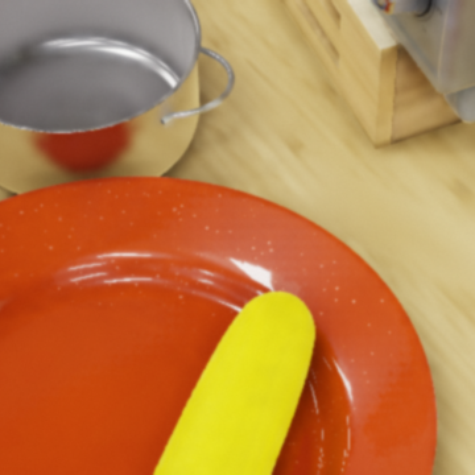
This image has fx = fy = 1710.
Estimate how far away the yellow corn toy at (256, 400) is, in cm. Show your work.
Physical size ≈ 4.1 cm
Edge pixels: (201, 374), (292, 417)
Apparent size = √((292 − 201)² + (417 − 374)²) = 101 px
Distance from the camera = focal length × physical size / apparent size = 1710 × 4.1 / 101 = 69.4 cm
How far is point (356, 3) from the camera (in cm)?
79.4
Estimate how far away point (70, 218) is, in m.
0.763
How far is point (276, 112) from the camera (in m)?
0.839
